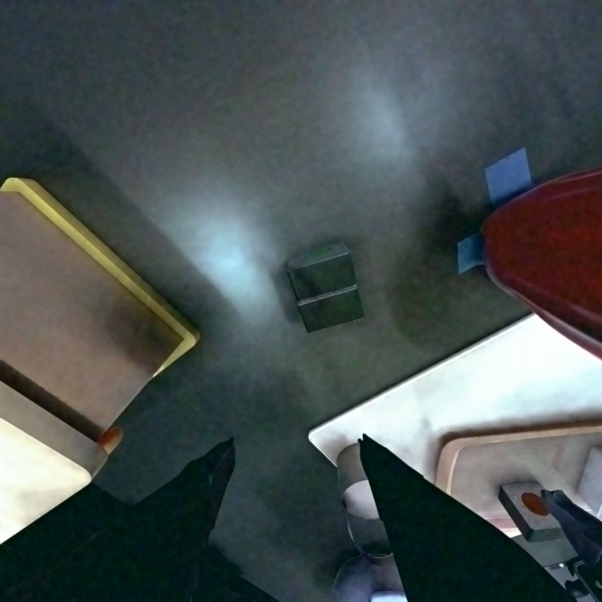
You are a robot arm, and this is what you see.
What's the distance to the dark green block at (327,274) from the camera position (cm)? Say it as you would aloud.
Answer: fourteen centimetres
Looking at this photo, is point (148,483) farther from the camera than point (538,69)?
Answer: yes
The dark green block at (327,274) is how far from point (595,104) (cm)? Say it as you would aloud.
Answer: eighteen centimetres
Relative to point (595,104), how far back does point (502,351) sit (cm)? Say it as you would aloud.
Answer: six centimetres
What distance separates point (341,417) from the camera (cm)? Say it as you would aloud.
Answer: twenty-two centimetres
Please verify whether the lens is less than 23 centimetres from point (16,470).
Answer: yes
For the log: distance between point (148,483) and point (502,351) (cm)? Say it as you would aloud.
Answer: thirty-seven centimetres
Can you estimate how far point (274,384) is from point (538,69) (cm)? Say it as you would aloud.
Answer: twenty-six centimetres
